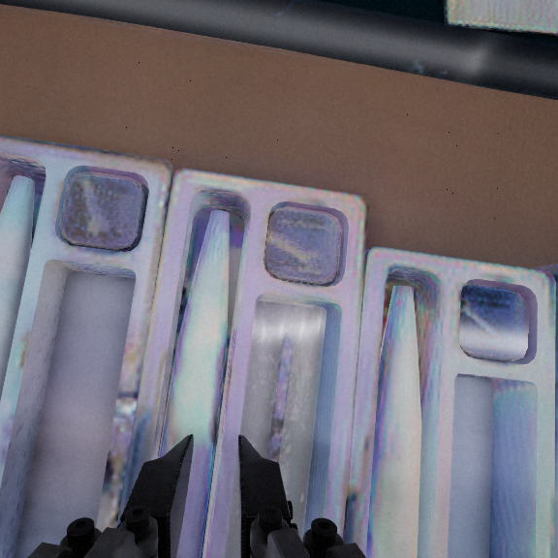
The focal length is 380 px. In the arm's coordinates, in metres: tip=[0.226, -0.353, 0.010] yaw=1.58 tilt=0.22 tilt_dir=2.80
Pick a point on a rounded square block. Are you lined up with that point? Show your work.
Rounded square block: at (481, 326)
Where the gripper would land: (214, 424)
Error right in the picture: about 0.144 m
Error up in the picture: about 0.048 m
Picture right, in the arm's axes = (cos(yaw), sin(yaw)) = (cos(1.58), sin(1.58)) = (-0.009, 1.000)
Picture up, in the arm's axes = (-sin(yaw), cos(yaw)) = (-1.000, -0.009)
Move = error right * picture right + error up * picture up = 0.144 * (-0.009, 1.000) + 0.048 * (-1.000, -0.009) = (-0.049, 0.144) m
New position = tip + move = (0.226, -0.353) + (-0.049, 0.144) = (0.177, -0.209) m
Distance to move = sqrt((-0.049)^2 + 0.144^2) = 0.152 m
Lined up (within 0.02 m)? 0.152 >= 0.02, so no
